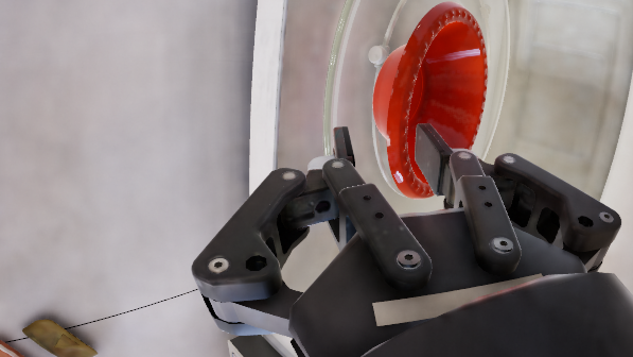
tool tip to the spot at (x=230, y=131): 13.4 centimetres
planar TCP move to the spot at (x=107, y=10): 16.2 centimetres left and 7.8 centimetres up
the spot at (x=80, y=34) L/R of the gripper: left
